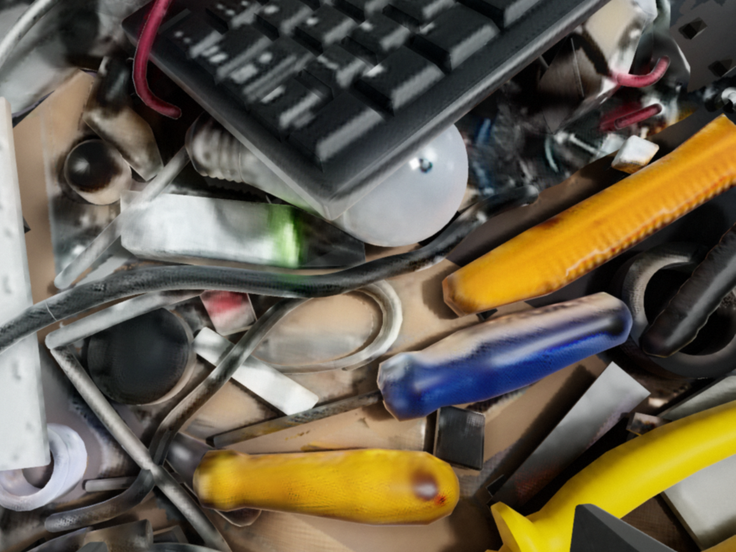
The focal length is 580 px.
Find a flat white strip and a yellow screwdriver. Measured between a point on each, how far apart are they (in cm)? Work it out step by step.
Flat white strip: pixel (296, 395), depth ≈ 21.5 cm
Yellow screwdriver: pixel (307, 477), depth ≈ 19.7 cm
Difference across the image ≈ 2.4 cm
Depth difference = 21.5 − 19.7 = 1.8 cm
Distance = √(difference across the image² + depth difference²) = √(2.4² + 1.8²) = 3.0 cm
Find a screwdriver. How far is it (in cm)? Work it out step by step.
Pixel: (453, 362)
Edges: (252, 438), (630, 312)
Size in pixels = √((630 − 252)² + (438 − 312)²) = 398 px
Real size ≈ 14.2 cm
Depth = focal length × real size ÷ size in pixels = 580 × 14.2 ÷ 398 = 20.7 cm
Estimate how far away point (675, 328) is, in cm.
20.7
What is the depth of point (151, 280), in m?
0.187
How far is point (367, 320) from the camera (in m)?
0.229
